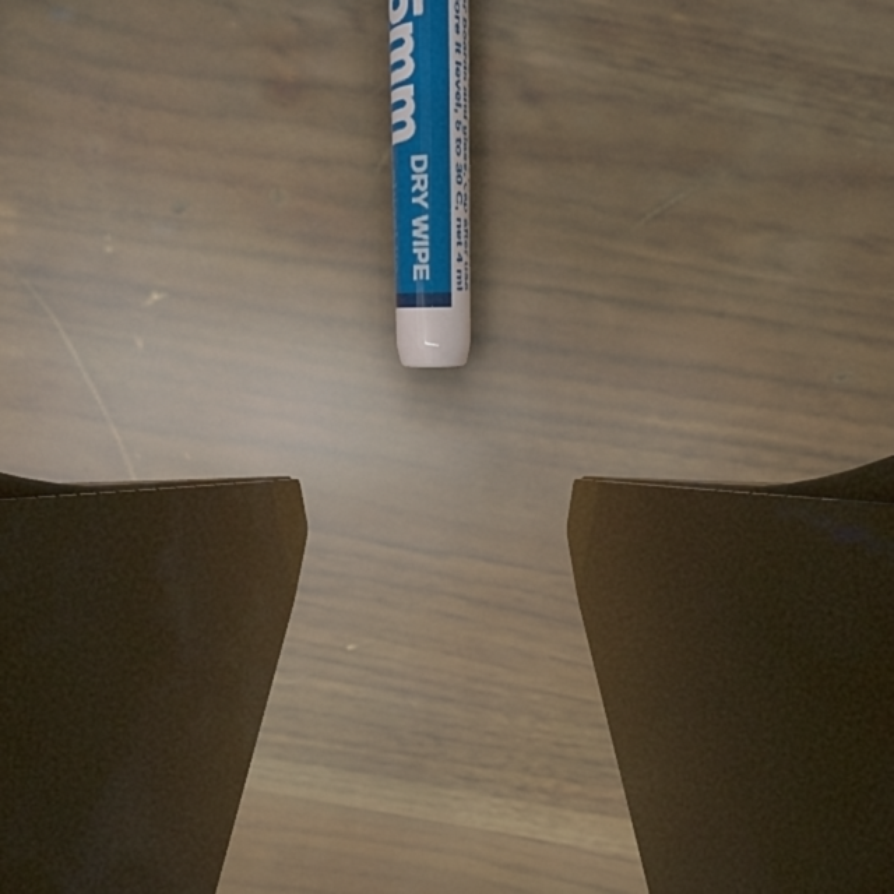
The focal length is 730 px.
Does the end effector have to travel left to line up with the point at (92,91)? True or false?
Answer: True.
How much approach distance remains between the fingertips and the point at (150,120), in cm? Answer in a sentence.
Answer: In the pointing direction, the distance still to close between the jaws and the point at (150,120) is 10.3 centimetres.
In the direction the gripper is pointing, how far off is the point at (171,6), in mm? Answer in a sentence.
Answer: The remaining forward travel before the fingers are even with the point at (171,6) is 115 millimetres.
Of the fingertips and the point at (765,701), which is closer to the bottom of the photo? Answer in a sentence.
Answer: The point at (765,701) is closer to the bottom edge than the fingertips.
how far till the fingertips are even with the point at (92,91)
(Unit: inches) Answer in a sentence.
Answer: To be level with the point at (92,91), the gripper must still advance 4.2 inches.
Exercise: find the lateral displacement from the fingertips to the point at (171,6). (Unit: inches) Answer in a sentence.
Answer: The lateral shift required before the jaws line up with the point at (171,6) is 2.5 inches left.
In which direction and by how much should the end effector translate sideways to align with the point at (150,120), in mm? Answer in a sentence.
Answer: Lining my fingers up with the point at (150,120) takes a sideways move of 70 millimetres left.
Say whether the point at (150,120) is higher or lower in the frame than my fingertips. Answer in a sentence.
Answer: The point at (150,120) is higher in the frame.
